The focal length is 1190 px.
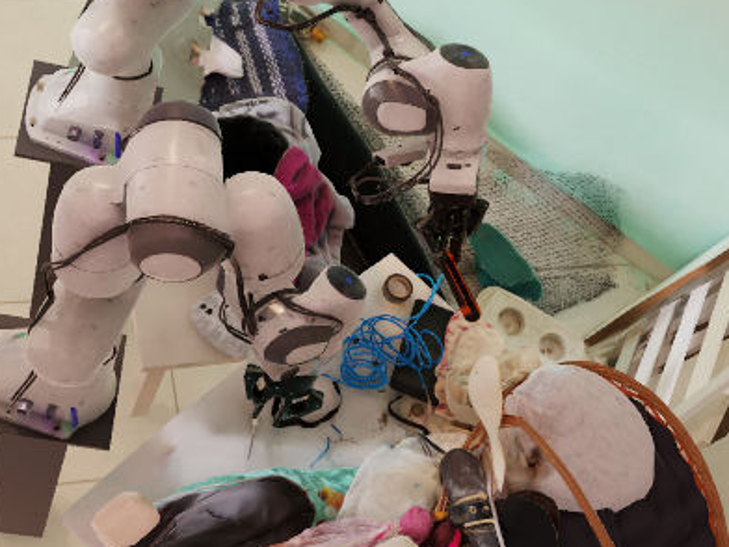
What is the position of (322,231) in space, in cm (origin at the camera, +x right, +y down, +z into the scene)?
(-8.8, -8.7, 249.1)

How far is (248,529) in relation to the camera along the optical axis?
1653 millimetres

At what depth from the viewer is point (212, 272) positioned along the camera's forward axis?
255.6 cm

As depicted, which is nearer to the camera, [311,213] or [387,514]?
[387,514]

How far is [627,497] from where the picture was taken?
190.7cm

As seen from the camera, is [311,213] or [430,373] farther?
[311,213]

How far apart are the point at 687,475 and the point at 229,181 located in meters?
0.998

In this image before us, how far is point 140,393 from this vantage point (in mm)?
2661

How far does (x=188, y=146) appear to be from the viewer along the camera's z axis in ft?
4.417

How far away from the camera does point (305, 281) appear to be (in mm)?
2345

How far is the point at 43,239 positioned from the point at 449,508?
1096 millimetres

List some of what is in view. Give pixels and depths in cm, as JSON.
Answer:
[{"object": "wicker basket", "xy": [705, 477], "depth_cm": 197.2}]

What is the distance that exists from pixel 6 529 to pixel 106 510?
1.081 meters

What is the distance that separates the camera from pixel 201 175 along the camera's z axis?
133.7 centimetres

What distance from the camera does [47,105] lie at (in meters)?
2.046

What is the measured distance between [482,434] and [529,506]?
12.9cm

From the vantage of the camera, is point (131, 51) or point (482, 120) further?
point (131, 51)

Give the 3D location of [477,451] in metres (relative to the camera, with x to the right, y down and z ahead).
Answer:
(0.176, 0.278, 1.865)
